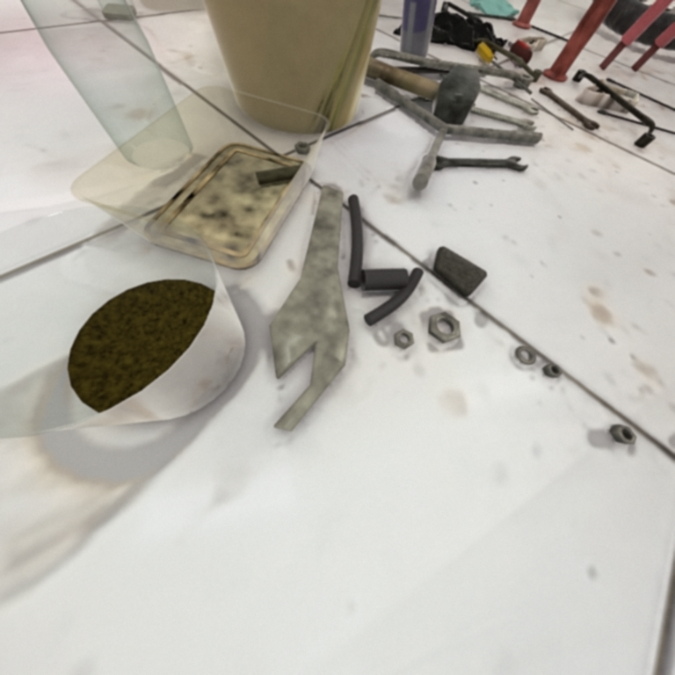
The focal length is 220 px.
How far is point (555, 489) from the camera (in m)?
0.119
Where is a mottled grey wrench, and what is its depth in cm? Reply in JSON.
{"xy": [316, 293], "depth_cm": 14.5}
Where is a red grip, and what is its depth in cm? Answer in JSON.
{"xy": [584, 28], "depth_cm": 32.3}
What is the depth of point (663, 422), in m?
0.140
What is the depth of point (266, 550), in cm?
9.8
